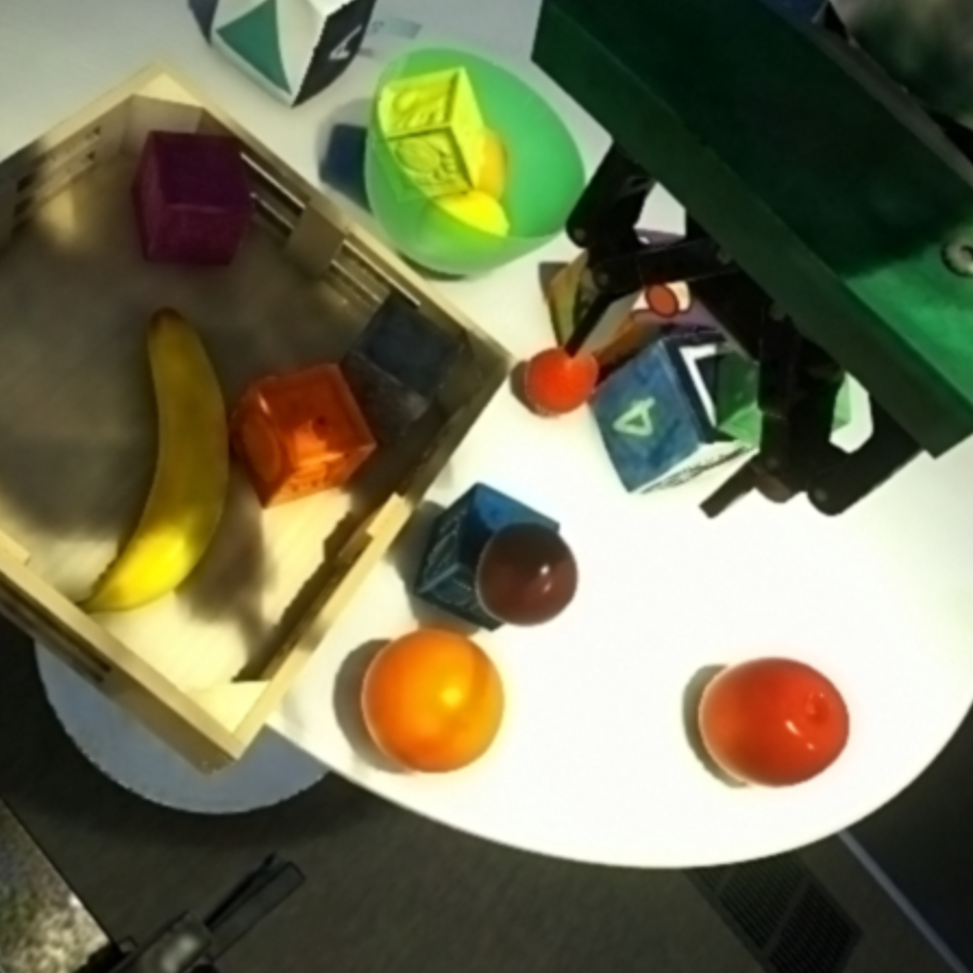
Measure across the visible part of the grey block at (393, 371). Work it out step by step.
Actual span ≈ 5.4 cm
Endpoints: (355, 344), (433, 399)
Span in the image = √((433 - 355)² + (399 - 344)²) = 95 px
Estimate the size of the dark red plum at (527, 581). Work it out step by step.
Actual span ≈ 5.3 cm
Endpoints: (527, 520), (527, 626)
Span in the image = 626 - 520 = 106 px
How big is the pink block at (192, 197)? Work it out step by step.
Actual span ≈ 7.4 cm
Endpoints: (192, 133), (192, 265)
Span in the image = 265 - 133 = 132 px
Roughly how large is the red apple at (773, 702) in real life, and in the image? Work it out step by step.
Actual span ≈ 7.4 cm
Endpoints: (773, 655), (773, 787)
Span in the image = 787 - 655 = 132 px
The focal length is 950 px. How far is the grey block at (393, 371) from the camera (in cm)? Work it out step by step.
Distance = focal length · actual span / span in the image = 950 · 5.4 / 95 = 54.0 cm
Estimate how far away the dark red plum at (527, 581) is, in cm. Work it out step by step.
Distance = focal length · actual span / span in the image = 950 · 5.3 / 106 = 47.5 cm
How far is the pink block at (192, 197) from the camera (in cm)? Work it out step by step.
Distance = focal length · actual span / span in the image = 950 · 7.4 / 132 = 53.3 cm
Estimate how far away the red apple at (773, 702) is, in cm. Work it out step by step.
Distance = focal length · actual span / span in the image = 950 · 7.4 / 132 = 53.3 cm
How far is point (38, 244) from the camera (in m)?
0.535
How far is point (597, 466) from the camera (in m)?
0.638
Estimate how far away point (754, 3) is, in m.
0.210
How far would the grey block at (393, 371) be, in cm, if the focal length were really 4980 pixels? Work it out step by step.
Distance = focal length · actual span / span in the image = 4980 · 5.4 / 95 = 283.1 cm
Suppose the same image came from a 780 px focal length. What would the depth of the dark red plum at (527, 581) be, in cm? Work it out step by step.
Distance = focal length · actual span / span in the image = 780 · 5.3 / 106 = 39.0 cm
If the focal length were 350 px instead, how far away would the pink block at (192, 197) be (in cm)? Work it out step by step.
Distance = focal length · actual span / span in the image = 350 · 7.4 / 132 = 19.6 cm
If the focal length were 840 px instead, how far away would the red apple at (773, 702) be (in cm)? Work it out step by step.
Distance = focal length · actual span / span in the image = 840 · 7.4 / 132 = 47.1 cm
